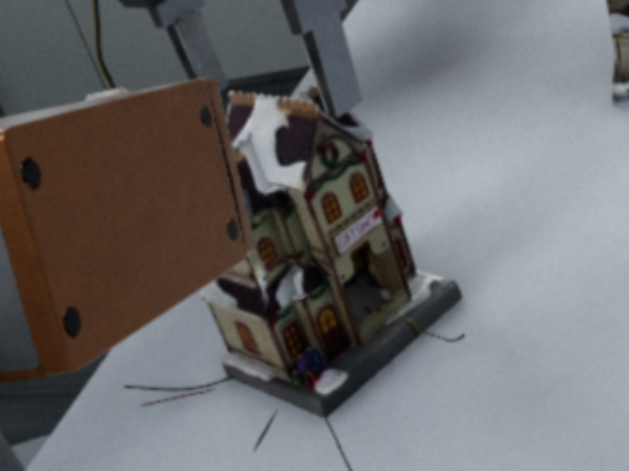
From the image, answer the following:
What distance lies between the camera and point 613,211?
56.0 cm

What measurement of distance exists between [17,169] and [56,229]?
13mm

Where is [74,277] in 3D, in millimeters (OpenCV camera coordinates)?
(-42, 8, 192)

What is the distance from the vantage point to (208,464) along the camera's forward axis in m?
0.484

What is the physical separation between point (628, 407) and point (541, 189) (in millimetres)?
201

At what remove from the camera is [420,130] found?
0.724 m

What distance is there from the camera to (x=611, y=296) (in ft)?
1.629

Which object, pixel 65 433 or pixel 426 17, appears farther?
pixel 426 17

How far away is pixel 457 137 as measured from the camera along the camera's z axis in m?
0.696

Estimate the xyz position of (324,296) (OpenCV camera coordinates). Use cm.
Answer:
(0.5, 2.8, 49.3)

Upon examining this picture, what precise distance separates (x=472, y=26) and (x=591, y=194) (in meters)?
0.320

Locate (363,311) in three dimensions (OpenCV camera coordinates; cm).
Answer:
(2.5, 3.9, 55.3)

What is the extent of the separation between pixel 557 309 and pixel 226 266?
290 mm

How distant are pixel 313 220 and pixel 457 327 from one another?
95 mm

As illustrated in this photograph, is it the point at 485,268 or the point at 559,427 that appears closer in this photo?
the point at 559,427

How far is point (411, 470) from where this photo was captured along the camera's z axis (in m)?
0.438

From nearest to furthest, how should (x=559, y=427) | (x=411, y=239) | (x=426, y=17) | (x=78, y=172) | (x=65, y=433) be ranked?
1. (x=78, y=172)
2. (x=559, y=427)
3. (x=65, y=433)
4. (x=411, y=239)
5. (x=426, y=17)

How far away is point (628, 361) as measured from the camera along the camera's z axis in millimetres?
453

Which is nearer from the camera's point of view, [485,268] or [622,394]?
[622,394]

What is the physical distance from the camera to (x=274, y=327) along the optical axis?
1.591 ft

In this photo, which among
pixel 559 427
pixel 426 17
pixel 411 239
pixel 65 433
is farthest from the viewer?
pixel 426 17

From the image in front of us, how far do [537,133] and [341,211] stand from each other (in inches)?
9.02

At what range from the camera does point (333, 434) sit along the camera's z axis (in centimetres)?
47.3
